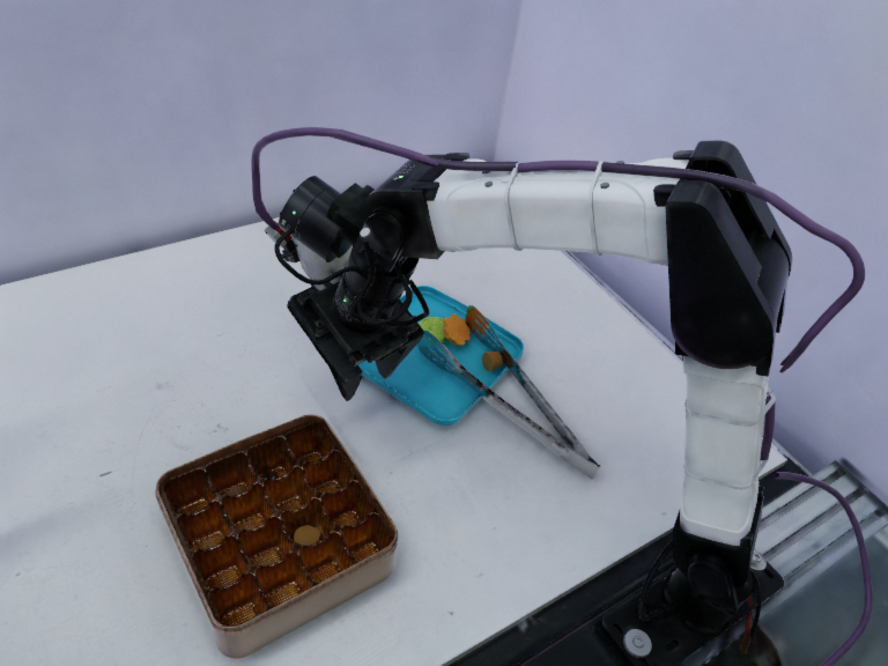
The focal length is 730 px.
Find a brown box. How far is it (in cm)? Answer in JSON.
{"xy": [347, 584], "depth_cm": 67.8}
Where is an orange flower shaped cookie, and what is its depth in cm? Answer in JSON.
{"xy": [460, 328], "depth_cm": 96.3}
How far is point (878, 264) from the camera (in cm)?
78.5
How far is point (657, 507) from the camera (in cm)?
82.2
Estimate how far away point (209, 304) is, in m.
0.975
